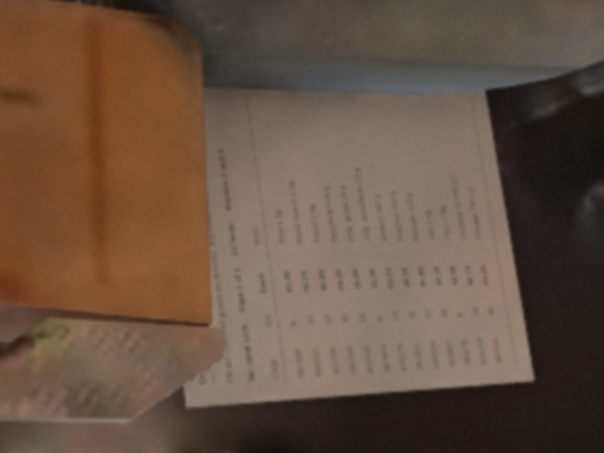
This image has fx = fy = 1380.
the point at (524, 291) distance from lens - 58.2 cm
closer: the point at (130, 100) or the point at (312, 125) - the point at (130, 100)
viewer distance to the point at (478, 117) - 59.2 cm
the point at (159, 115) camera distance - 41.1 cm
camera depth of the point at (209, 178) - 52.1 cm
